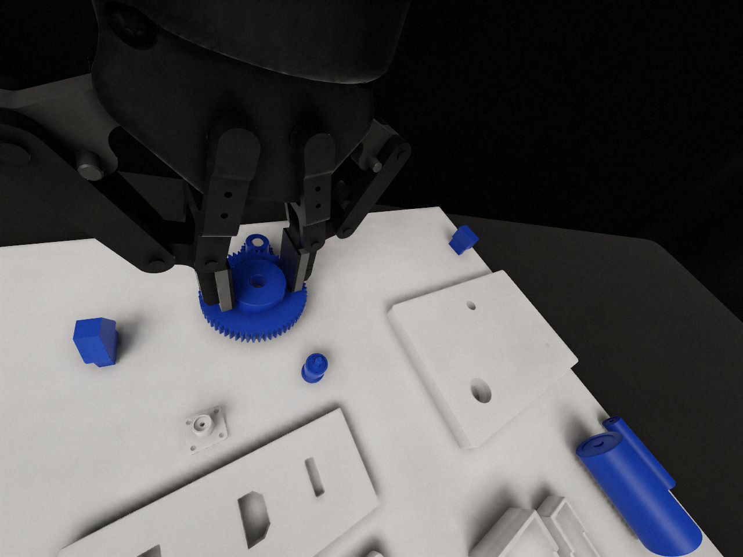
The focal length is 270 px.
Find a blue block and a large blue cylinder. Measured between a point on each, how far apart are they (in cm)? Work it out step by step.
Blue block: pixel (91, 332), depth: about 12.6 cm
Large blue cylinder: pixel (650, 523), depth: about 16.8 cm
Difference across the image: about 32.5 cm
Depth difference = 16.8 - 12.6 = 4.2 cm
Total distance = sqrt(difference across the image^2 + depth difference^2) = sqrt(32.5^2 + 4.2^2) = 32.8 cm
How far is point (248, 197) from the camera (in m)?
0.10
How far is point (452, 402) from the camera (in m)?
0.18
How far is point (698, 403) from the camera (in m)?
0.30
